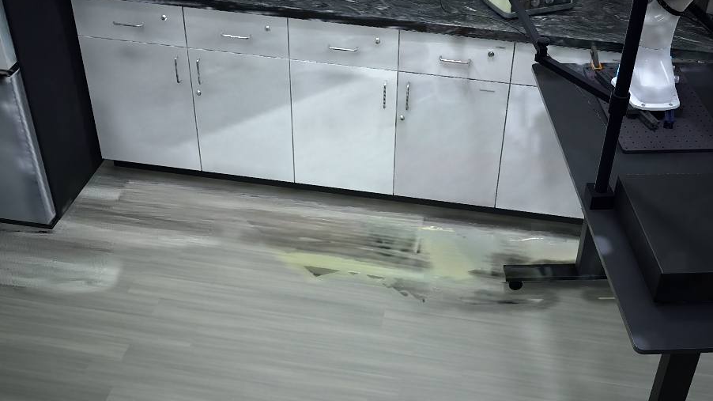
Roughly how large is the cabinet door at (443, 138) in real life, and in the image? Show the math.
True size ≈ 39.5 cm
Edges: (396, 133), (501, 145)
Size in pixels = √((501 - 396)² + (145 - 133)²) = 106 px
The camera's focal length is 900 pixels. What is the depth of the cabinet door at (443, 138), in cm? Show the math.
Depth = focal length × true size / size in pixels = 900 × 39.5 / 106 = 335.4 cm
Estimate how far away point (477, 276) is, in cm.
330.2
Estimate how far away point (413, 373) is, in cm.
291.5
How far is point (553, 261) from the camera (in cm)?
338.5
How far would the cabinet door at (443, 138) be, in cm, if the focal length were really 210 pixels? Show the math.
Depth = focal length × true size / size in pixels = 210 × 39.5 / 106 = 78.3 cm
